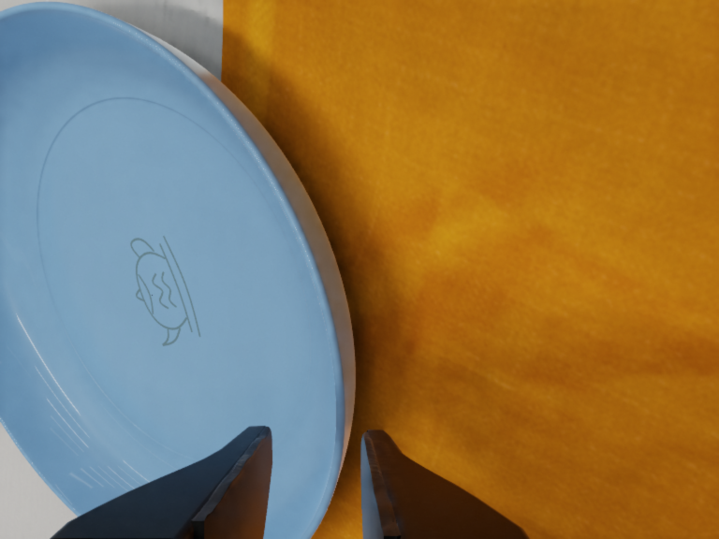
Along the approach vector, what's the offset from the TCP to the point at [92, 436]? [meters] Digits only.
Answer: 0.134
Before grasping the point at [435, 434], what lateral and vertical alignment move is needed? [meters] Digits only. Positive means right and up.
Answer: +0.033, +0.003
What direction, left or right, puts the gripper in line with the point at [558, 343]?
Answer: right
Point the gripper at the point at [558, 343]: going by the camera picture, up or down?
Answer: up
